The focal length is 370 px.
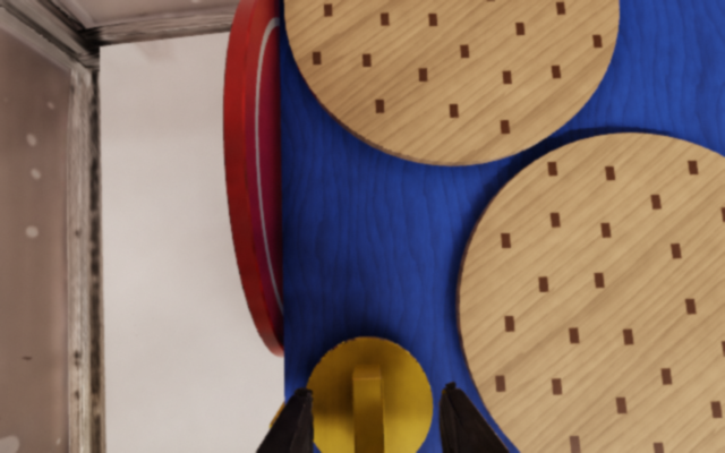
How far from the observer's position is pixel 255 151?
0.353 feet

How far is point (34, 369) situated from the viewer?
295mm

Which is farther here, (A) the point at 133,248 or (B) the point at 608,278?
(A) the point at 133,248

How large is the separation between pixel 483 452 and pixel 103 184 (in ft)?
1.107

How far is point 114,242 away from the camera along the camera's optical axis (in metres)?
0.293

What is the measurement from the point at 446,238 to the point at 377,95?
56 mm

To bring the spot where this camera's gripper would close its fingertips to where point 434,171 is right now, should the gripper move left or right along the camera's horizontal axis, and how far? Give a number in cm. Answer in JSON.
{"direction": "right", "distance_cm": 2.3}

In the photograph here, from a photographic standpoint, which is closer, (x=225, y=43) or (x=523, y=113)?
(x=523, y=113)

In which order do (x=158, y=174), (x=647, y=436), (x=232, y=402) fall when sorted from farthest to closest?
(x=158, y=174)
(x=232, y=402)
(x=647, y=436)

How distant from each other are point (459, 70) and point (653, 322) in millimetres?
106

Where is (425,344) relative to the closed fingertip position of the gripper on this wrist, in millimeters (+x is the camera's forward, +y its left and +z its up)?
(28, -18, 7)

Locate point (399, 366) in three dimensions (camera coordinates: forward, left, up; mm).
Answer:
(114, -12, -44)

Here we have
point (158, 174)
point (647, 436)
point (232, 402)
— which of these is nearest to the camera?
point (647, 436)

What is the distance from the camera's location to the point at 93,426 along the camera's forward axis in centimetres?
31.9

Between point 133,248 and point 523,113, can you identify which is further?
point 133,248

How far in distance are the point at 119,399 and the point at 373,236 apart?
0.273 meters

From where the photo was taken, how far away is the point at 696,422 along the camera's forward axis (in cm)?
11.5

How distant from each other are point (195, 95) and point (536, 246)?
296mm

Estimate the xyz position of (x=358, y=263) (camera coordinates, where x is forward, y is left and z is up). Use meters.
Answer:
(0.127, 0.001, -0.013)

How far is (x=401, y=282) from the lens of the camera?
0.126 m

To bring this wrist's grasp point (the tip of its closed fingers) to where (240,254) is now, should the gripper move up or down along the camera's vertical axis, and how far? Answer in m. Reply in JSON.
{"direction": "up", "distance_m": 0.039}

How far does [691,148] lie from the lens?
0.413 feet

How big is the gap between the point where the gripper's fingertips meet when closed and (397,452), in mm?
28

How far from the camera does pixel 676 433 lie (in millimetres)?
115

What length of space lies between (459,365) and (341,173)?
0.253ft

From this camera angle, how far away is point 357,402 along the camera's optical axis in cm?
9.9

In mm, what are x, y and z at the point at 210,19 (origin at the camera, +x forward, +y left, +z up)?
(336, 140, 190)
